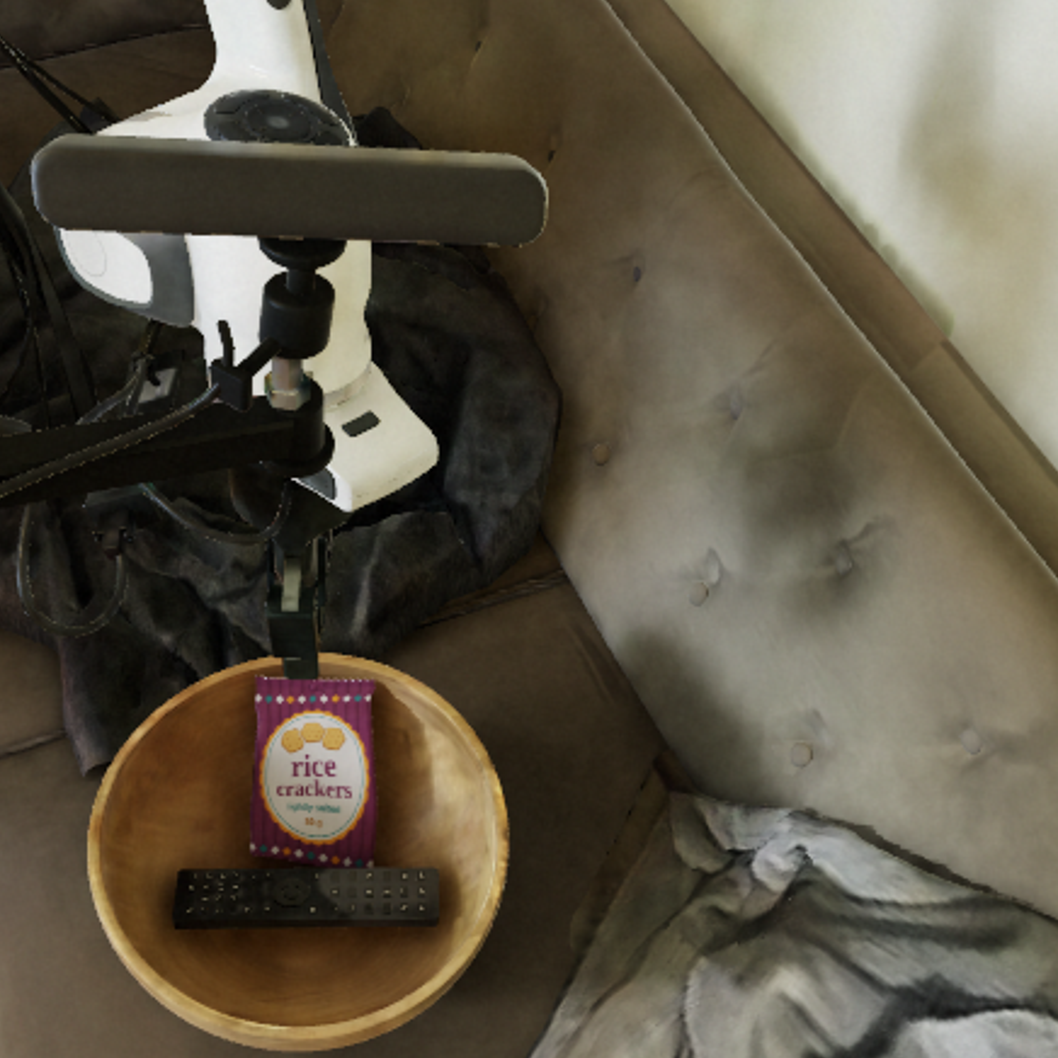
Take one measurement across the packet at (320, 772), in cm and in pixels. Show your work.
Actual size ≈ 8.8 cm
Endpoints: (252, 770), (375, 774)
Size in pixels = √((375 - 252)² + (774 - 770)²) = 123 px
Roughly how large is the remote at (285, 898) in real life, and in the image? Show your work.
Actual size ≈ 18.4 cm
Endpoints: (175, 899), (438, 897)
Size in pixels = √((438 - 175)² + (899 - 897)²) = 263 px
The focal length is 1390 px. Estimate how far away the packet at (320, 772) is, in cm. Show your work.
Depth = focal length · actual size / size in pixels = 1390 · 8.8 / 123 = 99.4 cm
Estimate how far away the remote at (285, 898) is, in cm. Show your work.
Depth = focal length · actual size / size in pixels = 1390 · 18.4 / 263 = 97.2 cm
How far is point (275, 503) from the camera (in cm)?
76.6
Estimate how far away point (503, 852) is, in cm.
93.6
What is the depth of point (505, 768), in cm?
112.2
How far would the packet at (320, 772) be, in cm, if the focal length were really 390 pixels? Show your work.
Depth = focal length · actual size / size in pixels = 390 · 8.8 / 123 = 27.9 cm
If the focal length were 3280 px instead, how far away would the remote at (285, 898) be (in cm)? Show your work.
Depth = focal length · actual size / size in pixels = 3280 · 18.4 / 263 = 229.5 cm
